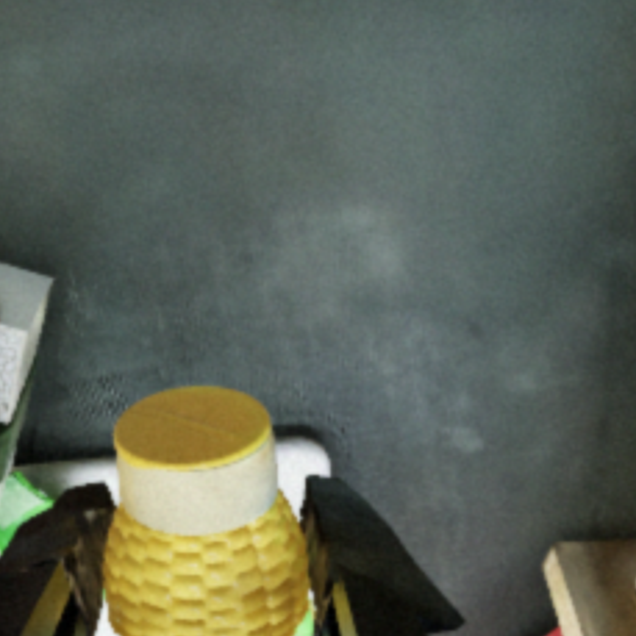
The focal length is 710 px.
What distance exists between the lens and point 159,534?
4.15 inches

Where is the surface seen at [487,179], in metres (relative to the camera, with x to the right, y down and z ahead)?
(0.038, -0.032, 0.156)

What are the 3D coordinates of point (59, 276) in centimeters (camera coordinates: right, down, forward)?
(-6.1, -1.1, 16.1)

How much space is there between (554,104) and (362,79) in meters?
0.04

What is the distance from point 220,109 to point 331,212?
0.03 metres

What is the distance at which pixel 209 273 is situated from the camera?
16.5 cm

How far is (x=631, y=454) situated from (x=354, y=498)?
127mm

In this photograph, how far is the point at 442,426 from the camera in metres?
0.20

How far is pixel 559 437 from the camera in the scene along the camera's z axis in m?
0.20

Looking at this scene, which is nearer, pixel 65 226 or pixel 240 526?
pixel 240 526

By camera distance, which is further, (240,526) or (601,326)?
(601,326)

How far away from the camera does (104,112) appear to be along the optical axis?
14.2 cm

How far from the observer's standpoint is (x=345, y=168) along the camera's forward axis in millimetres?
153

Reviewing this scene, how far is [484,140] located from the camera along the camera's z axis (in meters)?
0.15

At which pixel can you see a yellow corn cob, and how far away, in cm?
(215, 584), 10.5 cm

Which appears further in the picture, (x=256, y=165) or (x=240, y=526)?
(x=256, y=165)

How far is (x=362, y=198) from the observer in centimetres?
15.7
